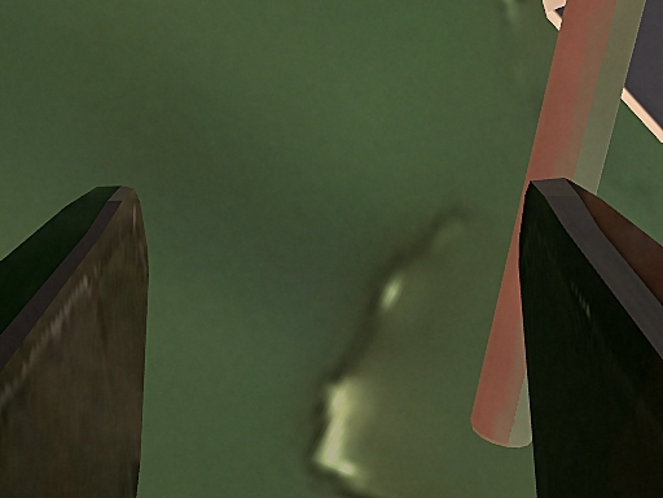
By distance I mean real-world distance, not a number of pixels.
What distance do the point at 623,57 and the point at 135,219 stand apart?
0.097m

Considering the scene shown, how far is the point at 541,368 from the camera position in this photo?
0.077 metres

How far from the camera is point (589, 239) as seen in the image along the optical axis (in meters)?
0.066

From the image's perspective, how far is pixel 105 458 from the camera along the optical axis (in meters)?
0.069

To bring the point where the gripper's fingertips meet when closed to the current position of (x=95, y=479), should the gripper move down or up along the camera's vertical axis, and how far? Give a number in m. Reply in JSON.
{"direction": "down", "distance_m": 0.018}

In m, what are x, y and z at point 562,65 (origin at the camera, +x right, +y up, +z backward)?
(0.044, 0.035, -0.134)

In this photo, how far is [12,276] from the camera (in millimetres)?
61

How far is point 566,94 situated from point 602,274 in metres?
0.083

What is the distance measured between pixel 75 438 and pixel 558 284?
0.158 ft

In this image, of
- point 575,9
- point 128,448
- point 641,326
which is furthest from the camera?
point 575,9

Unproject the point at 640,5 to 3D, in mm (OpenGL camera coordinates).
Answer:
(57, 44, -129)

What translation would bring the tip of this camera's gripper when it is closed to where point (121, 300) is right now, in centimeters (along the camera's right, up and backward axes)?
(-2.3, -0.2, 1.3)

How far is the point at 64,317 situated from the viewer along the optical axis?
0.194 feet

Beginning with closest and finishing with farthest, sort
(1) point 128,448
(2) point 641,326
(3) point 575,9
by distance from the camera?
1. (2) point 641,326
2. (1) point 128,448
3. (3) point 575,9

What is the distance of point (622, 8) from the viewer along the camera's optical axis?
12.8cm

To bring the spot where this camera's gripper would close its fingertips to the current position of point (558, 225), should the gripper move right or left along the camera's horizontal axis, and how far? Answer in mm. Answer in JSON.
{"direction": "right", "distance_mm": 21}

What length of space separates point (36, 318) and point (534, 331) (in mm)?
52

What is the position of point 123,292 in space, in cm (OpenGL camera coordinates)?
(-2.2, -0.5, -7.5)

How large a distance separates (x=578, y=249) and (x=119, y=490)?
5.1 centimetres

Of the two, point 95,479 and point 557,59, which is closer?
point 95,479

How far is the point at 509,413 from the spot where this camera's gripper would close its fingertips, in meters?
0.078

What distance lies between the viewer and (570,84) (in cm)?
13.3

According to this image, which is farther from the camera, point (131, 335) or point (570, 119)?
point (570, 119)

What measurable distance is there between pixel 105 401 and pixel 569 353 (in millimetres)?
46

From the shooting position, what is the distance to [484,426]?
15.2 centimetres

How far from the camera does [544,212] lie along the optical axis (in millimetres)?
75

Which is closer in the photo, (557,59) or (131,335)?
(131,335)
